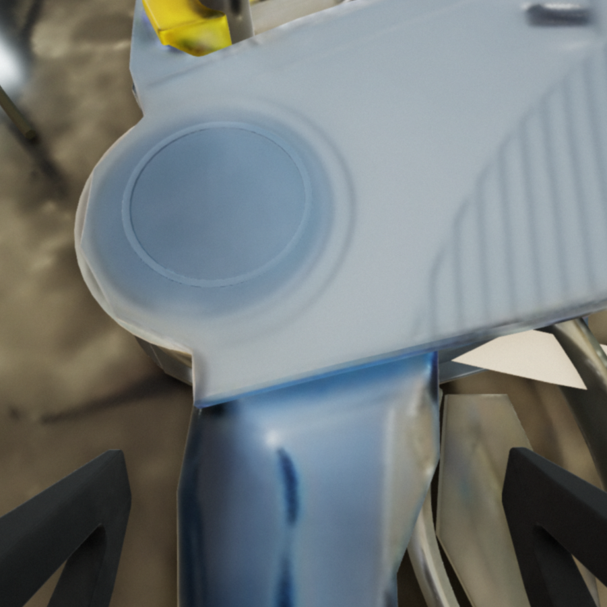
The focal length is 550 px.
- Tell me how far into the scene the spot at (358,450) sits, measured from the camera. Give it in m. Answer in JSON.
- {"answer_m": 0.112}
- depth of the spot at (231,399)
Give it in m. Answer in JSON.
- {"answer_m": 0.110}
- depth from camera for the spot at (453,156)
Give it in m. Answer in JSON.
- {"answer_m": 0.126}
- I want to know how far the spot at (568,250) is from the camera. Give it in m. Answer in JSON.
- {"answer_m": 0.117}
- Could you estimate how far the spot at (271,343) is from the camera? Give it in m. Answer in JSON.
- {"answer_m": 0.111}
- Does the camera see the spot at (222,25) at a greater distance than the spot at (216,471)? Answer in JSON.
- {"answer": true}
